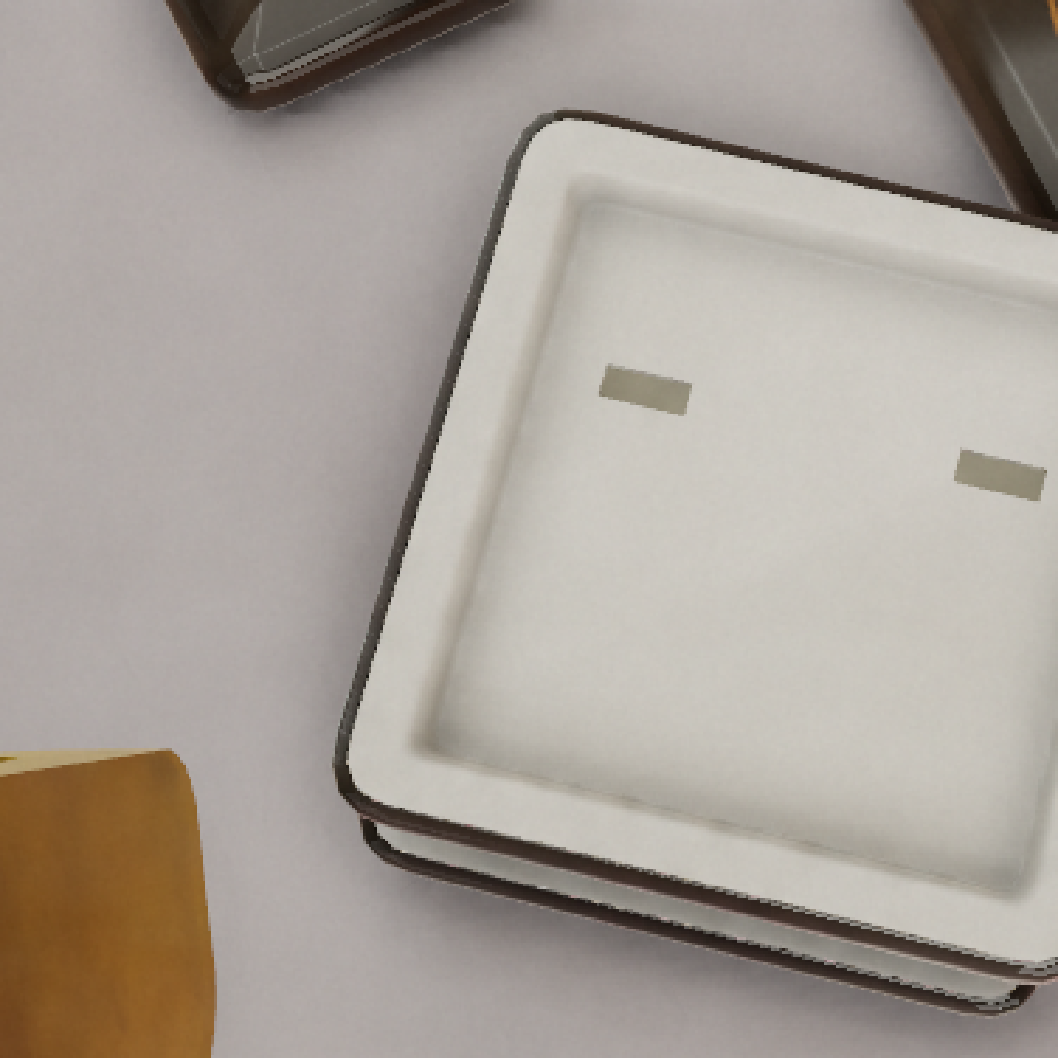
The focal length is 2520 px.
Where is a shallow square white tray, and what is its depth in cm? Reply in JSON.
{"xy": [828, 547], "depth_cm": 16.8}
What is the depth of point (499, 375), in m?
0.167
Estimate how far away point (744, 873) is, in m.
0.160
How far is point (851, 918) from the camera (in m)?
0.159
